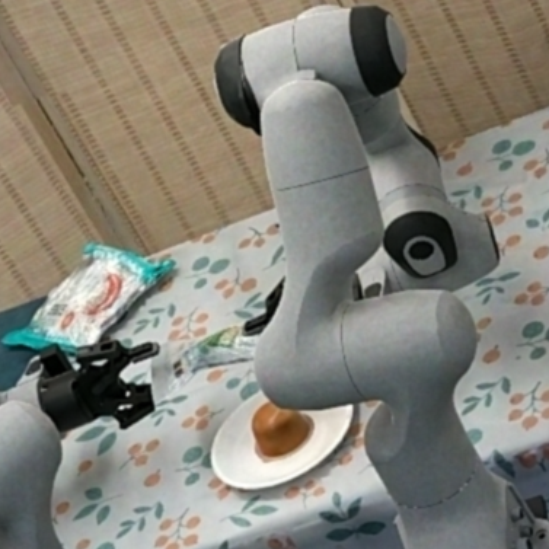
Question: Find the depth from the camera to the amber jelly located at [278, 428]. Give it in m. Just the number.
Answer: 3.13

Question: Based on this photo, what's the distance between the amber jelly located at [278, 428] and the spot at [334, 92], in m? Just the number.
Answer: 0.65

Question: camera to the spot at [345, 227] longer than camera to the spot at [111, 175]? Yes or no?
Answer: no

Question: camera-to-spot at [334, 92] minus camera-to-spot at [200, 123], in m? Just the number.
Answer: -1.42

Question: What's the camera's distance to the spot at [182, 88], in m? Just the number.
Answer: 3.99

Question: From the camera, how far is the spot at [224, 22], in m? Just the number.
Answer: 3.91

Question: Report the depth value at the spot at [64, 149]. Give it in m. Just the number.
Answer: 4.09

